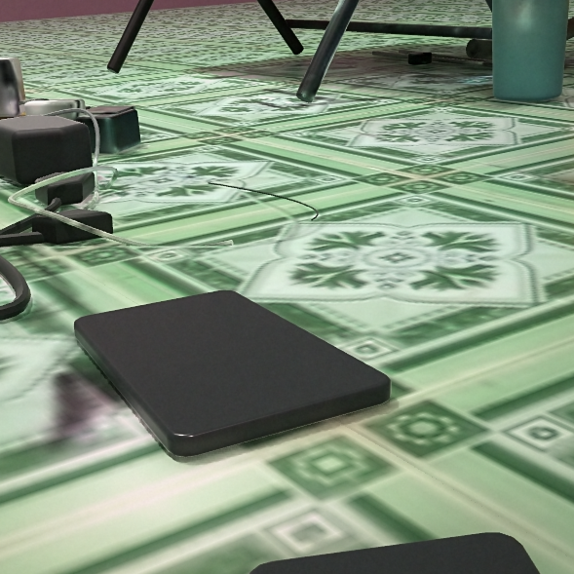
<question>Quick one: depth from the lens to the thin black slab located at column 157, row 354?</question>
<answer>42 cm.</answer>
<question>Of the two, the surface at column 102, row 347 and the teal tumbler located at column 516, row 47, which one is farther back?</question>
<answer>The teal tumbler located at column 516, row 47.</answer>
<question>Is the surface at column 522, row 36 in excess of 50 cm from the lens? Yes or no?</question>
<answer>Yes.</answer>
